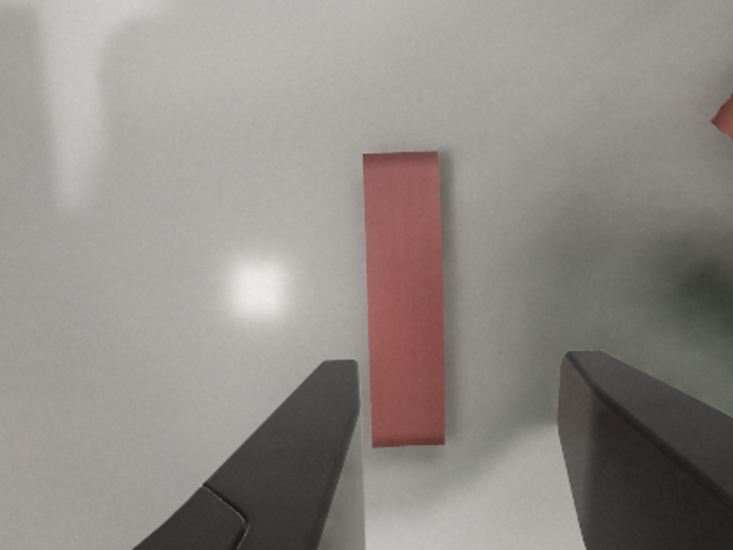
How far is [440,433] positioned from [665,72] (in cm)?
6.1

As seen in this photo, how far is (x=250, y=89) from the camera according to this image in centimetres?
13.8

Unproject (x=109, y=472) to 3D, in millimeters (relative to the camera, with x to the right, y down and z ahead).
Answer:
(-40, 30, 149)

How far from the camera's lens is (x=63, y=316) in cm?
14.3

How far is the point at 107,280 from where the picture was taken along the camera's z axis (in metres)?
0.143

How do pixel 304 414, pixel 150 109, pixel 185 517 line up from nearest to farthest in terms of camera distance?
pixel 185 517
pixel 304 414
pixel 150 109

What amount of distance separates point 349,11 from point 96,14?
3.5 centimetres

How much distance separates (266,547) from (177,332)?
8.2 cm

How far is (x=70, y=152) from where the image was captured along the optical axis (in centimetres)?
13.8

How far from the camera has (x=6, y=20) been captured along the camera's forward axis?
0.134 metres

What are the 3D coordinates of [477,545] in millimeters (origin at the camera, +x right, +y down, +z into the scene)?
(18, 43, 155)

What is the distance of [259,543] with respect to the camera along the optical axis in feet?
0.218

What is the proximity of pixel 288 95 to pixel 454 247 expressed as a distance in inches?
1.27

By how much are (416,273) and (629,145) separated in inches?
1.39

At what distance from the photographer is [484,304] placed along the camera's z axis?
0.147 meters

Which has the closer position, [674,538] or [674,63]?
[674,538]

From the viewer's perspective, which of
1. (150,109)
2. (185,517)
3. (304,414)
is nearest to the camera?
(185,517)

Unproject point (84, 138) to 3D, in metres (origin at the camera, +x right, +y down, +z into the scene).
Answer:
(-0.040, -0.019, 0.138)

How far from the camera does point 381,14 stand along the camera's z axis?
0.137 m

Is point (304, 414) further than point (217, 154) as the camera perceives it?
No

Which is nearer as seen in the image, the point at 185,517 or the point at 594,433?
the point at 185,517

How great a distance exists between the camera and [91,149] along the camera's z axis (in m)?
0.139

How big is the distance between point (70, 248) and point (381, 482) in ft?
0.193
